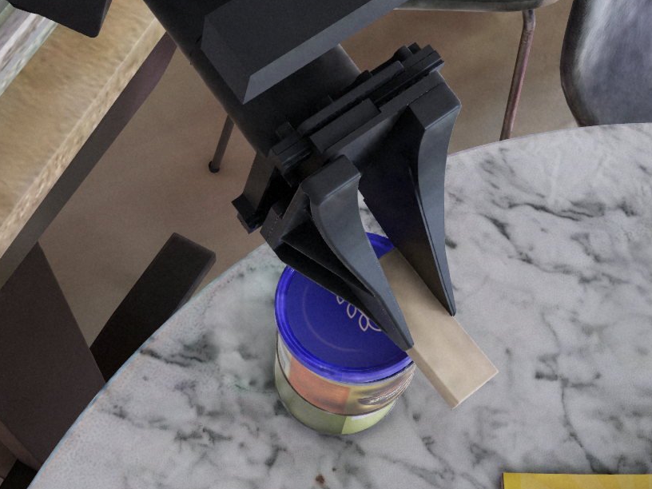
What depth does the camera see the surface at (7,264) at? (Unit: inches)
29.9 in
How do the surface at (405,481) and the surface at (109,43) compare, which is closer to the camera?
the surface at (405,481)
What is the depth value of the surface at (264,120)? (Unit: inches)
15.4 in
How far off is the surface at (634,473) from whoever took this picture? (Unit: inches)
24.3 in
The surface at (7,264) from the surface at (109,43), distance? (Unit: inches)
7.7 in
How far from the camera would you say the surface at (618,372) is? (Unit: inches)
25.4 in
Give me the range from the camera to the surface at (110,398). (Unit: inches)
24.2 in
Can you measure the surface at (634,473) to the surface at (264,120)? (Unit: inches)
14.7 in
